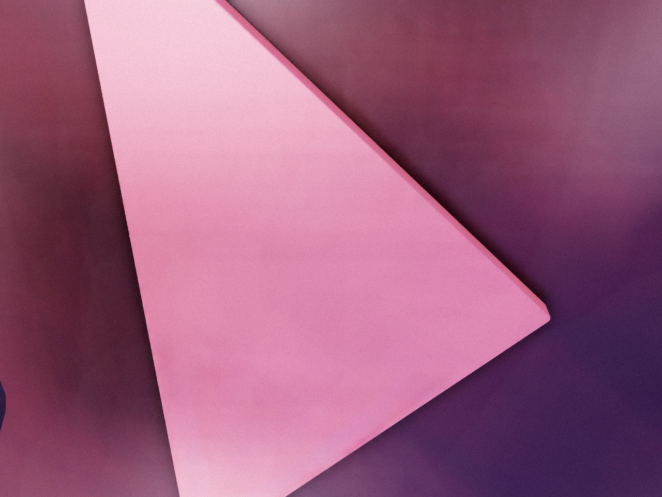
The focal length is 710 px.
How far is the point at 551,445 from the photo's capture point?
141 mm

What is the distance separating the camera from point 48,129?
0.10m

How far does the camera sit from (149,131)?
9.9 centimetres

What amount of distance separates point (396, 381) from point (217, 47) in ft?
0.21

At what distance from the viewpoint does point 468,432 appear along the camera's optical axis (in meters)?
0.14

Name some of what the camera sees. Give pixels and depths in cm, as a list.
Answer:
- large pink triangle (267,386): 12.7 cm

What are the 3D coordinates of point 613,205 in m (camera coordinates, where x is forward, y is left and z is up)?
(0.110, -0.044, 0.007)

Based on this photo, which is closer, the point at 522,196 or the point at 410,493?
the point at 522,196

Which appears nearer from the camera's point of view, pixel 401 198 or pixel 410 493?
pixel 401 198

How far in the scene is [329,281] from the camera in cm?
11.4

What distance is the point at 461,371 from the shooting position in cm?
12.5

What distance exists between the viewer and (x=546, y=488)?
0.488 feet

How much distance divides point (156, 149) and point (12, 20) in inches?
0.97

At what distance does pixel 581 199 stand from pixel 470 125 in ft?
0.07

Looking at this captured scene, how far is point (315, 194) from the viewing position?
0.343ft

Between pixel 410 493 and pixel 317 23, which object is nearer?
pixel 317 23

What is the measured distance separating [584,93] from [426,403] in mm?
64

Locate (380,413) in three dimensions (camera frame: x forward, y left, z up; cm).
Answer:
(13.1, -0.9, -3.0)
